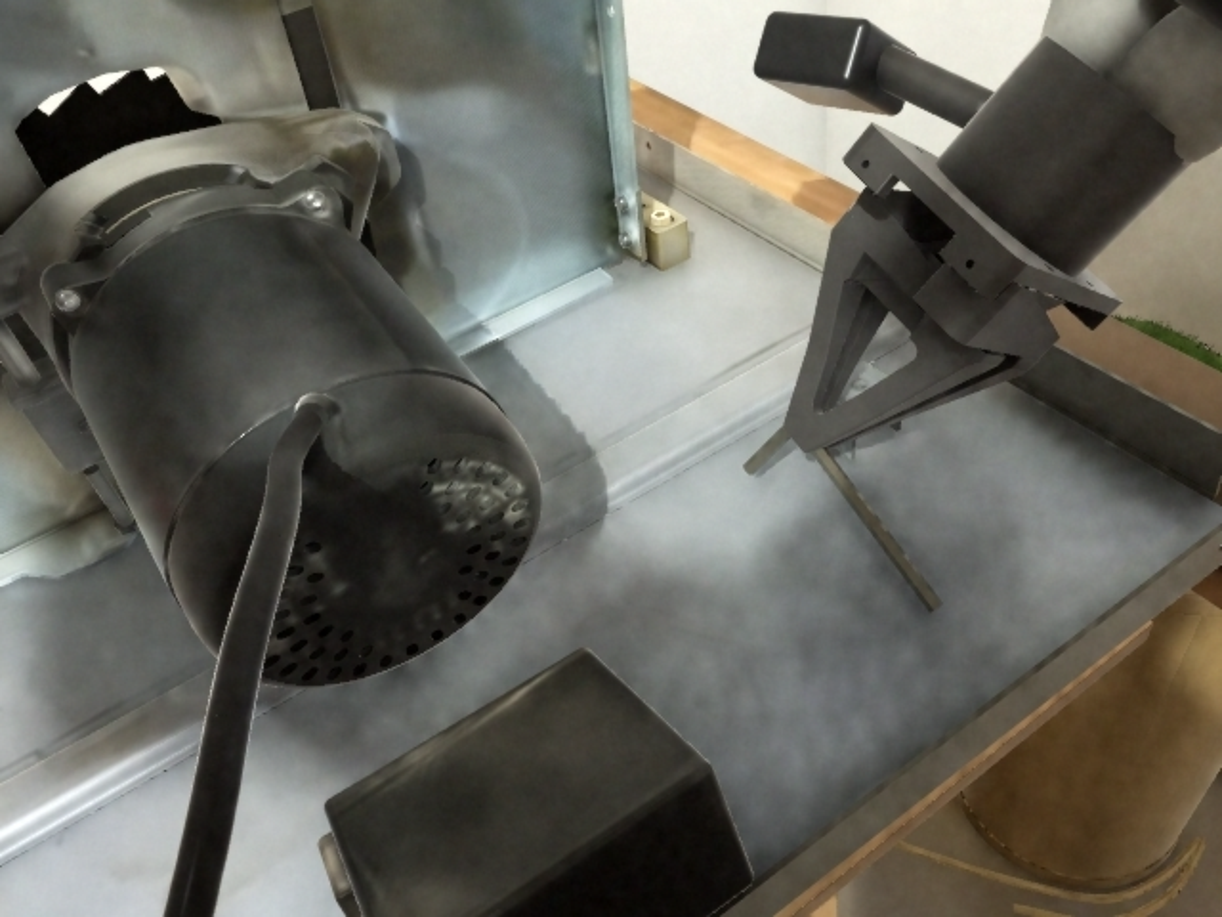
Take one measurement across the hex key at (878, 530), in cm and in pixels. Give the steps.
Actual size: about 6.7 cm
Edges: (819, 451), (937, 609)
Apparent size = sqrt((937 - 819)^2 + (609 - 451)^2) = 197 px
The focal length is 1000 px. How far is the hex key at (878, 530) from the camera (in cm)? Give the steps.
Depth = focal length * actual size / apparent size = 1000 * 6.7 / 197 = 34.0 cm
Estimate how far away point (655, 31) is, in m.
1.057
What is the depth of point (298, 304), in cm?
28.8
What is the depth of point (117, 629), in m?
0.380
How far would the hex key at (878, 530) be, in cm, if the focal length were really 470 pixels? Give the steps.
Depth = focal length * actual size / apparent size = 470 * 6.7 / 197 = 16.0 cm
